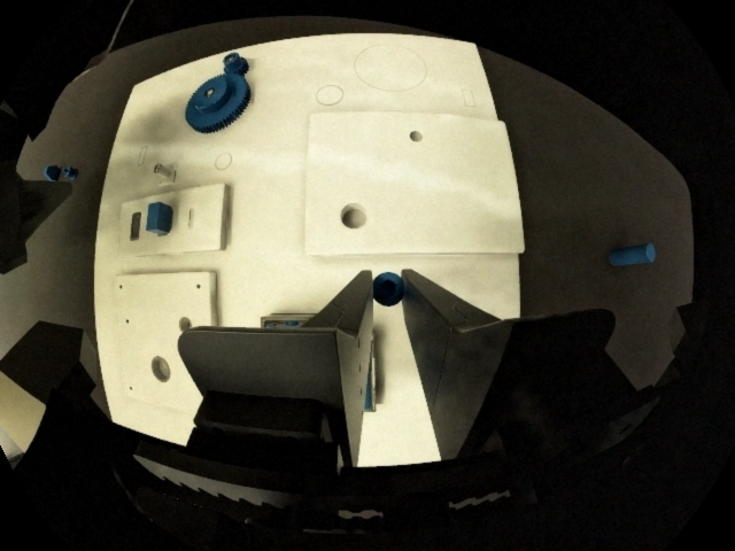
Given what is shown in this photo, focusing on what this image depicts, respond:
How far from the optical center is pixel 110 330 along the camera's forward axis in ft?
0.590

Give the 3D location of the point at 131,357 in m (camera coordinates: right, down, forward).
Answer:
(-0.201, 0.070, 0.171)

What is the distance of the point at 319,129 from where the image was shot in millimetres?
175

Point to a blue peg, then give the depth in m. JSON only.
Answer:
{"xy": [647, 249], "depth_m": 0.147}

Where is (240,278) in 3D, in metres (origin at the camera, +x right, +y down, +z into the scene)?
(-0.090, 0.002, 0.184)

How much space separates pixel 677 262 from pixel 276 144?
0.479 meters

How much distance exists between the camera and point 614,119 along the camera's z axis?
20.4 centimetres

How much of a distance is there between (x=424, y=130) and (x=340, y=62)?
0.105 meters

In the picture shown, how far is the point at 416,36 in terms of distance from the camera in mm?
195

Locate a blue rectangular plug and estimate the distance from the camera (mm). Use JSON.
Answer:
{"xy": [156, 210], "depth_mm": 160}

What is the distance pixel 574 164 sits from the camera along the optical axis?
7.88 inches

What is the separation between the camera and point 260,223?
0.186 metres

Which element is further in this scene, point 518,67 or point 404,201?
point 518,67

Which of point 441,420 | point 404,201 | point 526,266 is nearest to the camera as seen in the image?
point 441,420

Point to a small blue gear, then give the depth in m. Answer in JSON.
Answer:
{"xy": [240, 67], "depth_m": 0.181}

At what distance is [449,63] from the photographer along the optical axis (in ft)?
0.638

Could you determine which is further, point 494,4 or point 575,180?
point 494,4

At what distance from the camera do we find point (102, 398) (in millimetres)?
183

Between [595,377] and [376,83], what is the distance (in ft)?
0.781

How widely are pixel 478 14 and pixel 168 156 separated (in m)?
0.644
